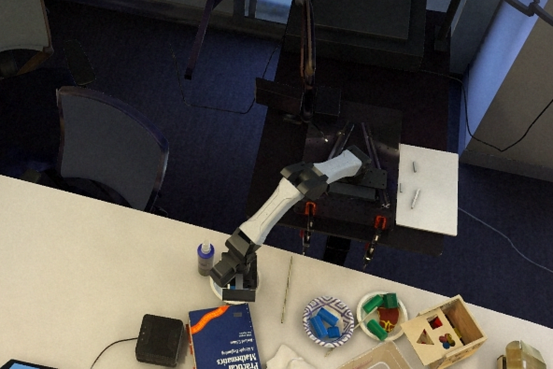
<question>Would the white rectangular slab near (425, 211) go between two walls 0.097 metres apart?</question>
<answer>No</answer>
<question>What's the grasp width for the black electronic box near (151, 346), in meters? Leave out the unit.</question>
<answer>0.12</answer>
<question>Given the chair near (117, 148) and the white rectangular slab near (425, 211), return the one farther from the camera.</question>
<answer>chair</answer>
